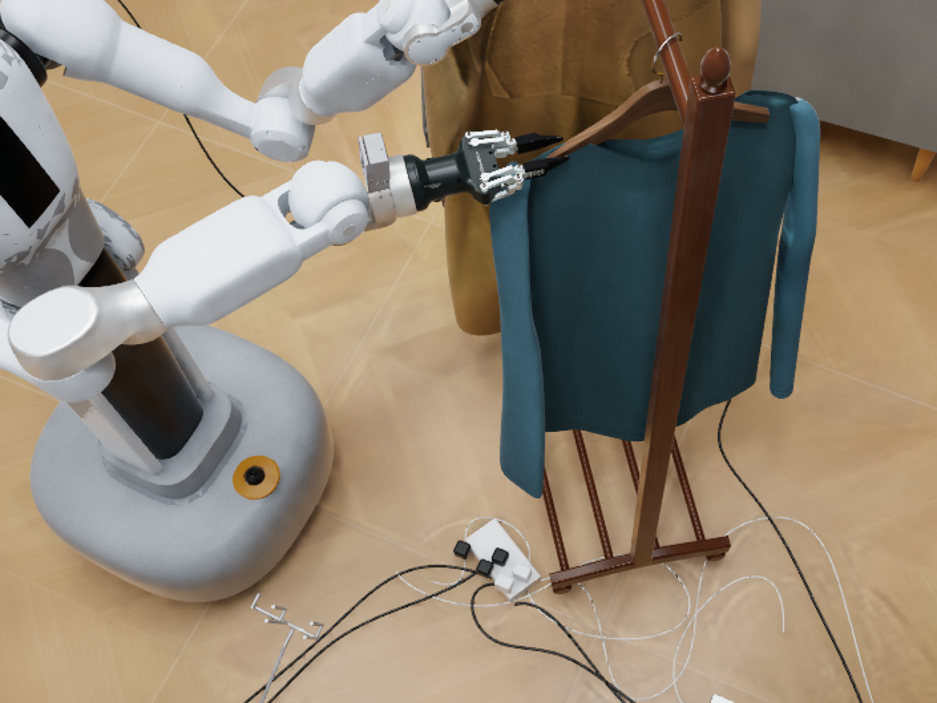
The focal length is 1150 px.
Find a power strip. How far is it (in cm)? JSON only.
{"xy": [504, 558], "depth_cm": 248.5}
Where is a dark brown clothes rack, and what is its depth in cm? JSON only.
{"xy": [695, 194], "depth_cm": 128.3}
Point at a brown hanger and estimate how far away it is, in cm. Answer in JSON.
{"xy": [649, 101], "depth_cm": 138.8}
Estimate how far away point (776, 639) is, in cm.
246.6
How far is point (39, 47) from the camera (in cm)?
153.0
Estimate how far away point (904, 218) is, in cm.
290.1
